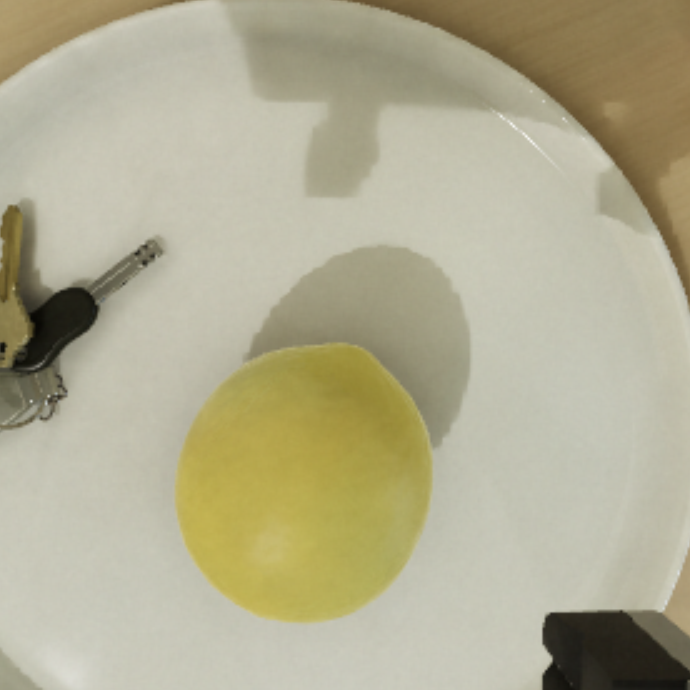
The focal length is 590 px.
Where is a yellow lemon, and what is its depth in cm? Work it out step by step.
Position in the image: (348, 463)
Endpoints: (303, 348), (303, 624)
Size in pixels = 624 − 348 = 276 px
True size ≈ 6.7 cm
Depth = focal length × true size / size in pixels = 590 × 6.7 / 276 = 14.3 cm
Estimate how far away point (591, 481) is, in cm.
19.3
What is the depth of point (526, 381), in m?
0.193
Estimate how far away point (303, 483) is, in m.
0.135
